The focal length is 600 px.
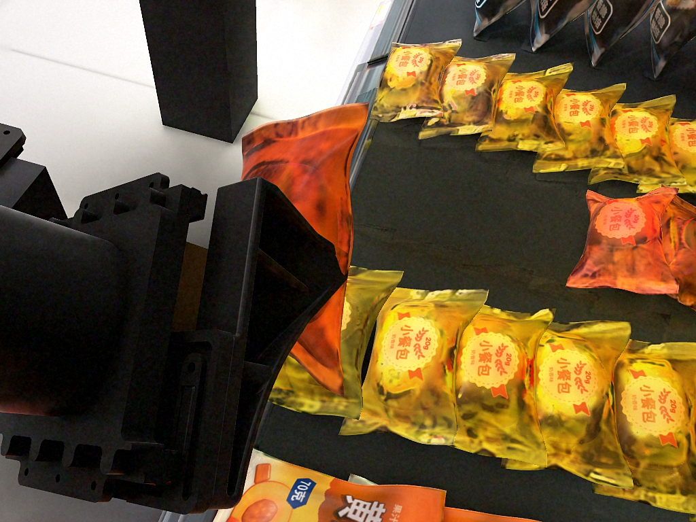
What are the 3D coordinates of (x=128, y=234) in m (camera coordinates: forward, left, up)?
(0.184, 0.068, 0.008)

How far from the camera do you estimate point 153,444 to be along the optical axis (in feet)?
0.521

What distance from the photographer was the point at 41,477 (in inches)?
7.30

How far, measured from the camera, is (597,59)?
2.204 ft

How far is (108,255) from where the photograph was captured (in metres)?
0.178

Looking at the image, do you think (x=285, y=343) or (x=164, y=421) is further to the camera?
(x=285, y=343)

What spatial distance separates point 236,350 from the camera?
17.4cm

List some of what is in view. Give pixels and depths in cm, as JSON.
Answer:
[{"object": "bun packet", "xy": [422, 374], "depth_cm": 38.3}]

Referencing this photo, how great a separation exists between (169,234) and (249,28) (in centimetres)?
95.4

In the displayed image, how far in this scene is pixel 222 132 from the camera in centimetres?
110.6

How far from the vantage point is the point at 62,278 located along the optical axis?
0.524 feet

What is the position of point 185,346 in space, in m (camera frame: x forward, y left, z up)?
(0.182, 0.049, -0.026)

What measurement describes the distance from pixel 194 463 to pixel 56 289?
6.0cm

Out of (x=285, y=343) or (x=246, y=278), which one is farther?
(x=285, y=343)

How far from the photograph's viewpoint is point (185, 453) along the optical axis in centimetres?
16.6

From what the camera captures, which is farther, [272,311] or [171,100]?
[171,100]

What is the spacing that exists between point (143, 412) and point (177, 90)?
0.984 metres
